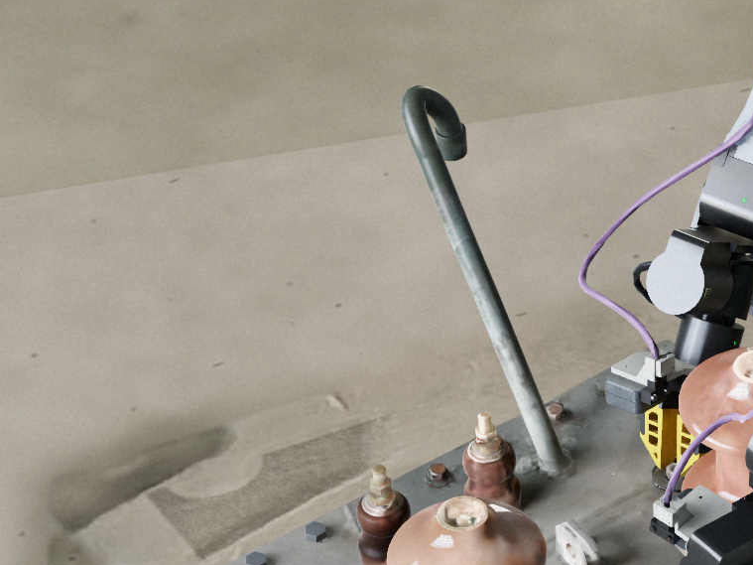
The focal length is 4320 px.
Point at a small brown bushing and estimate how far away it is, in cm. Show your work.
Location: (499, 460)
Edge pixels: (462, 463), (515, 459)
Size in the image = sqrt((515 - 462)^2 + (463 - 459)^2) = 53 px
Real size: about 4.7 cm
Distance = focal length * real size / size in the image = 4320 * 4.7 / 53 = 383.1 cm
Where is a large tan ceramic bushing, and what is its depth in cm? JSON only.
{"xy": [494, 554], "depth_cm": 348.0}
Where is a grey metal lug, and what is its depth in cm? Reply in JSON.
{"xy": [587, 549], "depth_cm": 376.2}
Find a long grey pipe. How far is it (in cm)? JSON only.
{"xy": [447, 148], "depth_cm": 389.0}
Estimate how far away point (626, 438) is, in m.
3.925
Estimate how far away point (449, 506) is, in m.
3.501
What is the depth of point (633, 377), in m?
3.790
